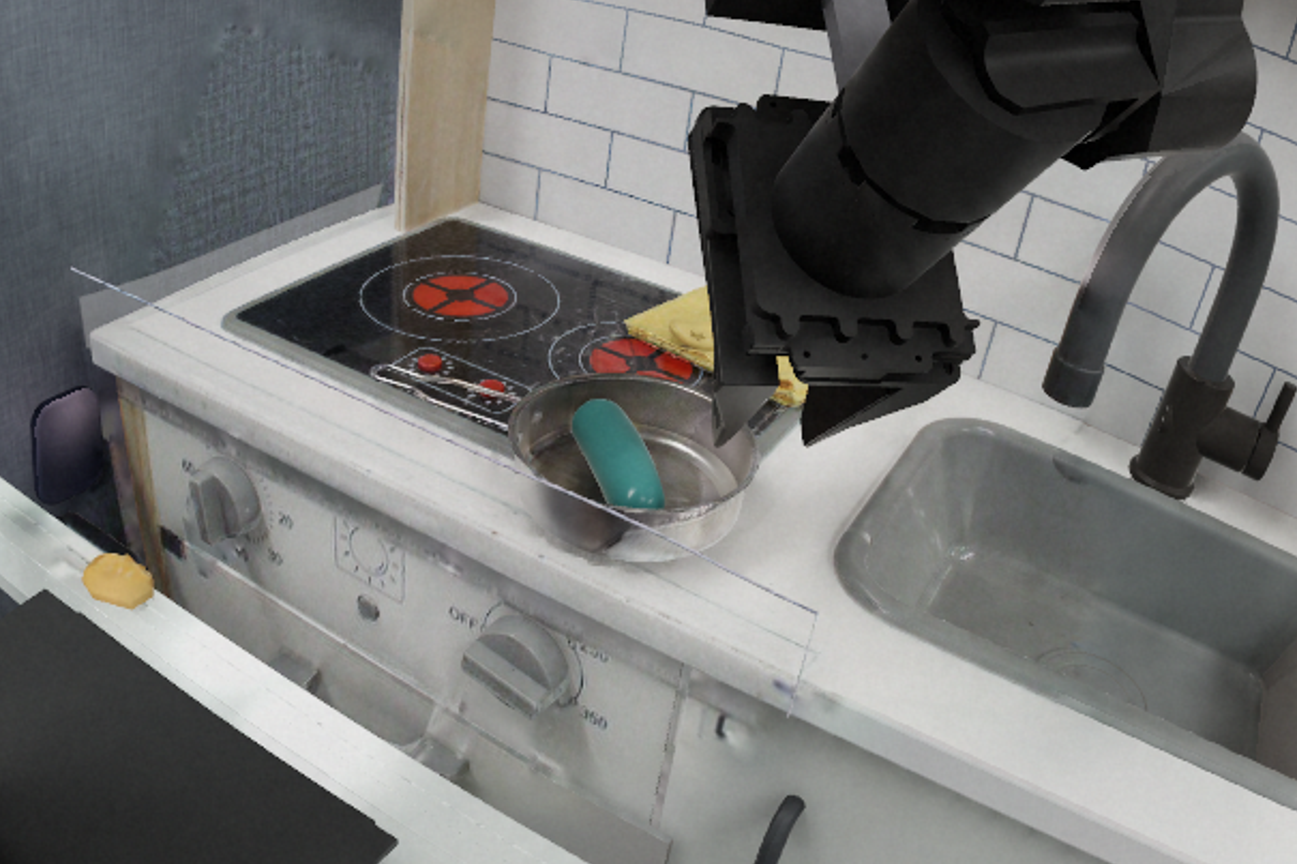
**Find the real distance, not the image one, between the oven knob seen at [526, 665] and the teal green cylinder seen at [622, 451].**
about 9.5 cm

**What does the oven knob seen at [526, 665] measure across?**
about 4.1 cm

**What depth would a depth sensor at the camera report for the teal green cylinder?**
about 41.2 cm

